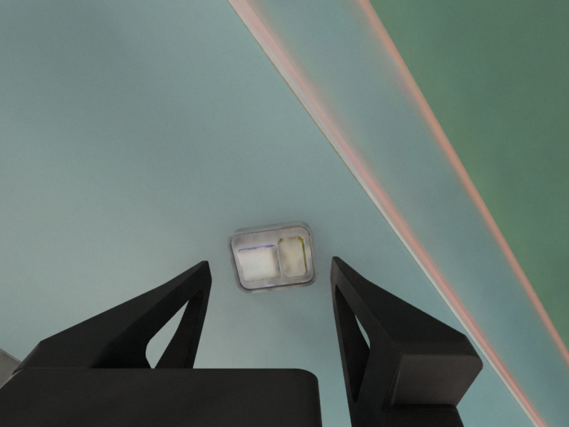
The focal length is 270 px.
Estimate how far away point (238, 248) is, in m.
0.139
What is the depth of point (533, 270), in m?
0.153
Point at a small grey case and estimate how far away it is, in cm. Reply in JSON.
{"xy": [255, 252], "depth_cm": 13.9}
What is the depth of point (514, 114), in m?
0.124
